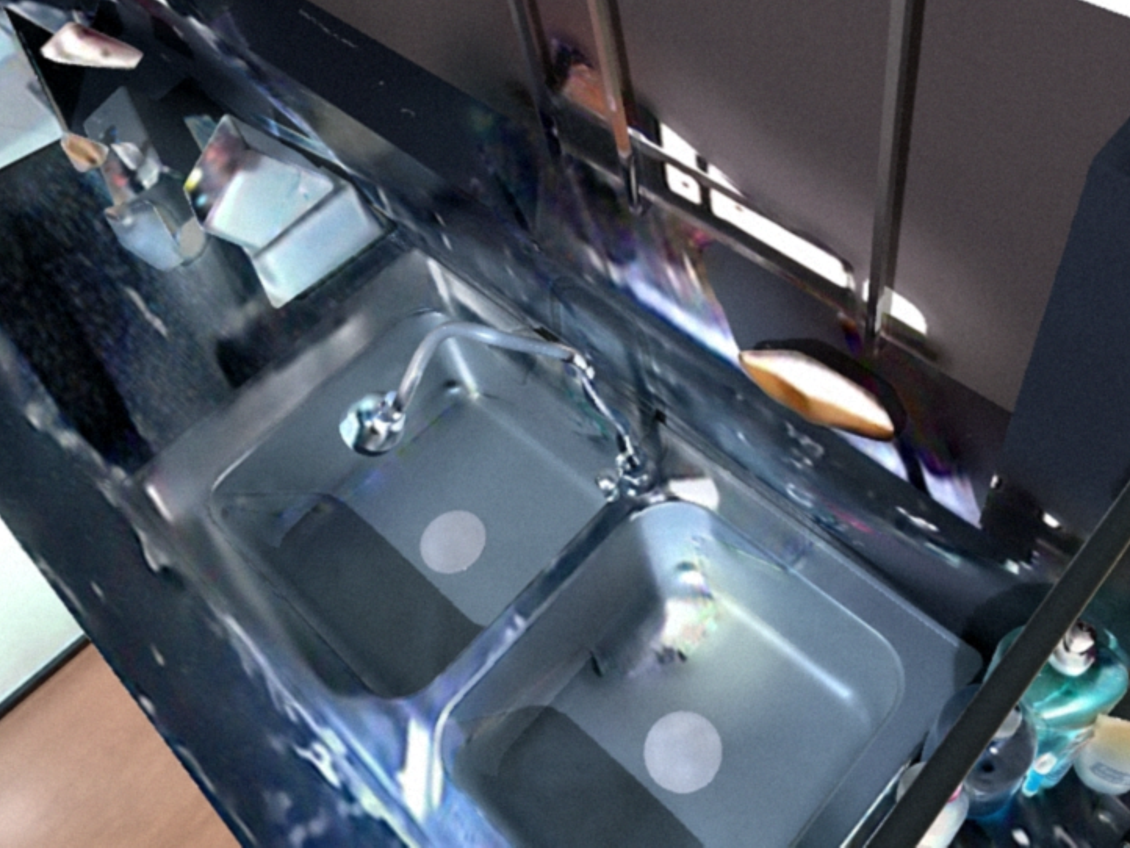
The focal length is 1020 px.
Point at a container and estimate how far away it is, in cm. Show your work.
Pixel: (252, 182)
Edges: (197, 161), (298, 218)
Size in the image = √((298 − 197)² + (218 − 161)²) = 116 px
True size ≈ 14.4 cm
Distance from the camera = focal length × true size / size in the image = 1020 × 14.4 / 116 = 126.6 cm
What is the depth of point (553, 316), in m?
1.19
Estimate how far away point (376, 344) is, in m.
1.27
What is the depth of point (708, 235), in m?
1.03
